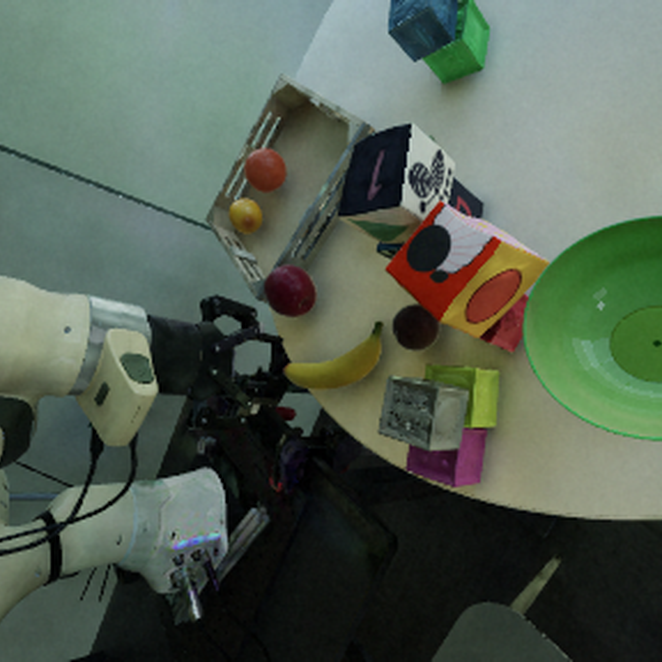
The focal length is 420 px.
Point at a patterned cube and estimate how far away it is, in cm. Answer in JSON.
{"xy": [398, 162], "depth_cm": 35.3}
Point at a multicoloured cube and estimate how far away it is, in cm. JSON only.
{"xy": [453, 267], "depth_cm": 32.8}
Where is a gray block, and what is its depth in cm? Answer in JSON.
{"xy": [419, 403], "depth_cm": 35.9}
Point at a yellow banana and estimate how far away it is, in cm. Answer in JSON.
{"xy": [350, 362], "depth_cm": 52.1}
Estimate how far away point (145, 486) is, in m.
0.644
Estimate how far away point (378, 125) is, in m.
0.612
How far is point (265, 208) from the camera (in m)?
0.774
